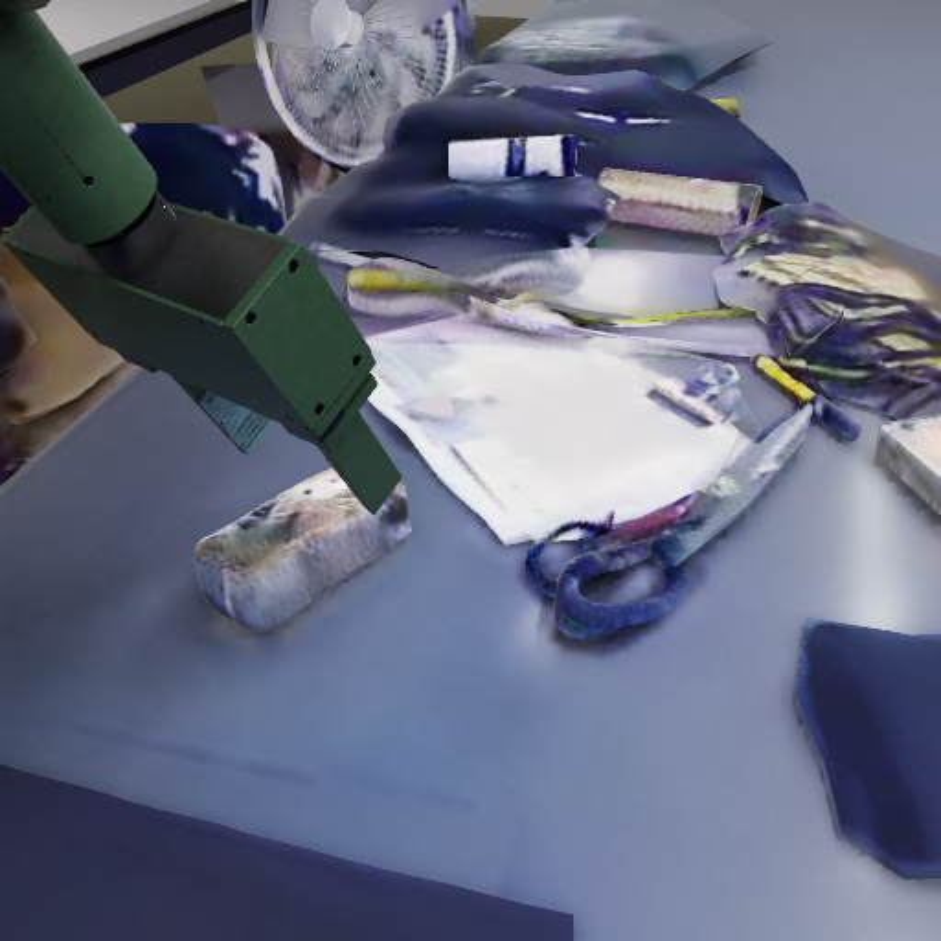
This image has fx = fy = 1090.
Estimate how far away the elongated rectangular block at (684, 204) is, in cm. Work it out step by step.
True size ≈ 13.4 cm
Endpoints: (619, 197), (757, 213)
Apparent size = sqrt((757 - 619)^2 + (213 - 197)^2) = 139 px
Depth = focal length * true size / apparent size = 1090 * 13.4 / 139 = 105.1 cm
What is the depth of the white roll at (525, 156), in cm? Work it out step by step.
True size ≈ 12.6 cm
Endpoints: (448, 159), (575, 155)
Apparent size = sqrt((575 - 448)^2 + (159 - 155)^2) = 127 px
Depth = focal length * true size / apparent size = 1090 * 12.6 / 127 = 108.1 cm
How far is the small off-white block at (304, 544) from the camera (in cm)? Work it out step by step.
True size ≈ 12.6 cm
Endpoints: (206, 601), (404, 487)
Apparent size = sqrt((404 - 206)^2 + (601 - 487)^2) = 228 px
Depth = focal length * true size / apparent size = 1090 * 12.6 / 228 = 60.2 cm
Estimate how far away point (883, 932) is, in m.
0.426
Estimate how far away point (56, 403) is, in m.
2.108
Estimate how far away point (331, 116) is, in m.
1.602
